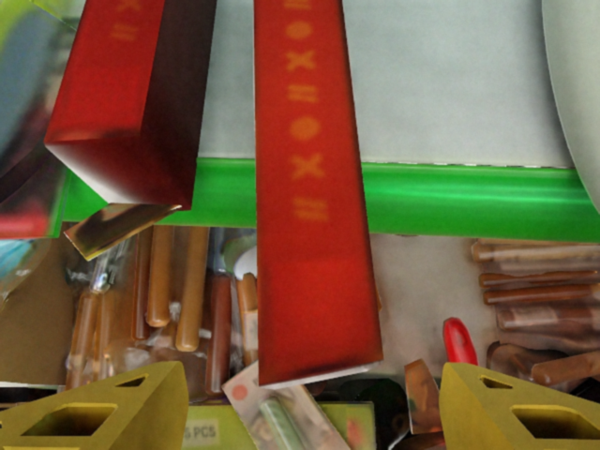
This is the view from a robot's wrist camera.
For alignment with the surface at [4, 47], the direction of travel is left.
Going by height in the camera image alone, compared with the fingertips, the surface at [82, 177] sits higher.
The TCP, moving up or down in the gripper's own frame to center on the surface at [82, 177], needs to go 2.7cm up.
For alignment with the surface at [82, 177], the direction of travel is left.
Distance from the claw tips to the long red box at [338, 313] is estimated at 1.5cm.
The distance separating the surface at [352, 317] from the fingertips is 1.6cm.
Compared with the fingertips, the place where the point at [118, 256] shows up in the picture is higher.
